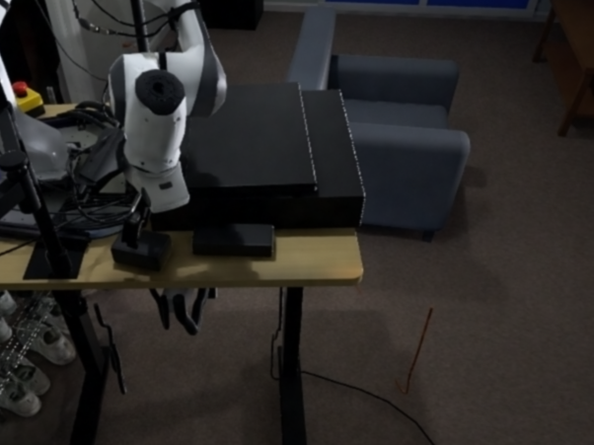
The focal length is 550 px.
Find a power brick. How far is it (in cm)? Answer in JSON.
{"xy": [248, 239], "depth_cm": 108.7}
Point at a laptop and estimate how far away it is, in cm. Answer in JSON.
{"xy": [228, 161], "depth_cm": 113.9}
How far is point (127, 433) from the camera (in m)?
2.028
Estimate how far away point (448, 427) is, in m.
1.987
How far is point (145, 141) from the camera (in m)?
0.796
